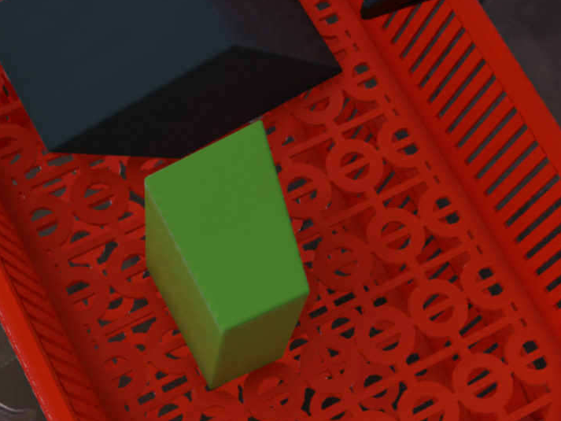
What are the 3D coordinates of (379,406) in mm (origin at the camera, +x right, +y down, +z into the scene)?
(49, 98, 603)

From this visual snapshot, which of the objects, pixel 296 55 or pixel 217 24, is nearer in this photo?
pixel 217 24

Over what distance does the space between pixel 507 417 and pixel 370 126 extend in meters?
0.184

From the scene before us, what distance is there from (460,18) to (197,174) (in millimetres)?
134

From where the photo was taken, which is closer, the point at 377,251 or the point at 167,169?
the point at 167,169

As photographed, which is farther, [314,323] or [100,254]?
[100,254]

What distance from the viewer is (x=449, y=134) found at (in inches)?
19.21

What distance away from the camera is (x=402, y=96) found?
0.506 m

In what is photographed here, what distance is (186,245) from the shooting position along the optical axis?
38.1cm

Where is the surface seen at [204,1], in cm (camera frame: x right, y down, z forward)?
(-2.8, -7.9, 45.7)

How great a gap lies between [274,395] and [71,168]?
121mm

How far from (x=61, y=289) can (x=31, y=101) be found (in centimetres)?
7.3

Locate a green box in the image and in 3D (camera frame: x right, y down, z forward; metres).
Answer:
(220, 199), at (-0.019, -0.004, 0.386)

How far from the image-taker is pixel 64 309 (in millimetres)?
460

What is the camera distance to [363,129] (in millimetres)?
600

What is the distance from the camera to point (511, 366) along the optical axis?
469mm

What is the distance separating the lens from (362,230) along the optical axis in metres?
0.635

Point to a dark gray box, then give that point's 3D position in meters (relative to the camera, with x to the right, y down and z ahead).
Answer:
(234, 41), at (-0.017, -0.063, 0.454)

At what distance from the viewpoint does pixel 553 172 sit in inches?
17.41
